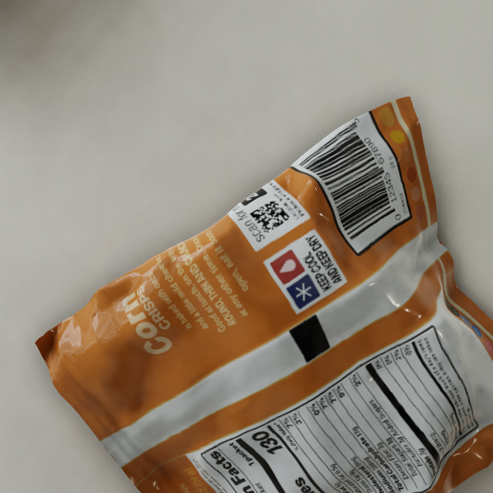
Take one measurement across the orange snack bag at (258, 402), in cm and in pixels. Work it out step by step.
Actual size ≈ 14.2 cm
Opposite edges: (135, 486), (453, 272)
Apparent size = √((453 - 135)² + (486 - 272)²) = 383 px
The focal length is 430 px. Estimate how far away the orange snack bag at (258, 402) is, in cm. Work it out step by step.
Distance = focal length × actual size / apparent size = 430 × 14.2 / 383 = 15.9 cm
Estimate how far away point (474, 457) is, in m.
0.153
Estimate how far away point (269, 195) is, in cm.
13.4
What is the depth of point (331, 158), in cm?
13.4
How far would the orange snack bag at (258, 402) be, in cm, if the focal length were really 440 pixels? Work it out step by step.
Distance = focal length × actual size / apparent size = 440 × 14.2 / 383 = 16.3 cm
